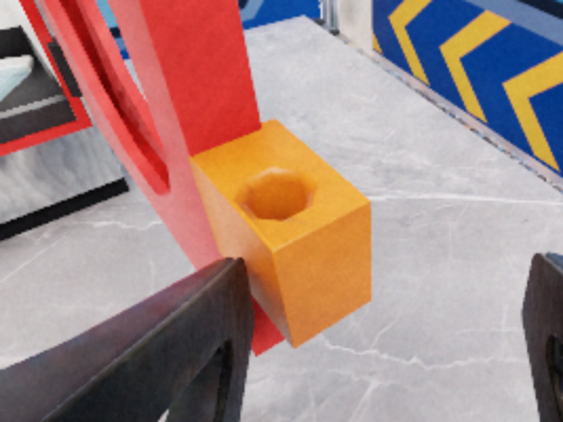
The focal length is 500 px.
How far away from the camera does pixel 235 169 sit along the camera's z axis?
80 mm

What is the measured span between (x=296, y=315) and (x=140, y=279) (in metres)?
0.207

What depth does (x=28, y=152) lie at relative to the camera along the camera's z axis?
0.928 ft

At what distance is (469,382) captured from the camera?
19.7 centimetres

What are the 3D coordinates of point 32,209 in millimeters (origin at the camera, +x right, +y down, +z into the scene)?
(-129, 0, 301)

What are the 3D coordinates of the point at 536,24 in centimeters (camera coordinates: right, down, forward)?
(18.2, -13.3, 32.8)

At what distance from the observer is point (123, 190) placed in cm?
32.0

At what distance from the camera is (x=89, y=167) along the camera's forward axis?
302mm

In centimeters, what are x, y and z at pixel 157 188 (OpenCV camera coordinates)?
(-3.3, -0.6, 15.0)

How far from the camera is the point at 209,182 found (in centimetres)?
8.0

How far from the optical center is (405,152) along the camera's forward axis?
320mm

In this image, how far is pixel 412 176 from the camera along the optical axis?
30.2cm

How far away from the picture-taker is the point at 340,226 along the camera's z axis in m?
0.070
